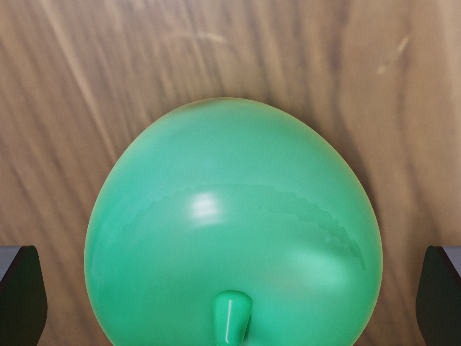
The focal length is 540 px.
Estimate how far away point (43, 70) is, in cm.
16.0
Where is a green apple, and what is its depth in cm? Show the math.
Position in the image: (204, 245)
Edges: (89, 221), (377, 221)
Span in the image = 377 − 89 = 288 px
Actual span ≈ 6.0 cm
Distance = focal length × actual span ÷ span in the image = 540 × 6.0 ÷ 288 = 11.2 cm
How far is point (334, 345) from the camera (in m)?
0.118
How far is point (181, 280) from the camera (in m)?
0.109
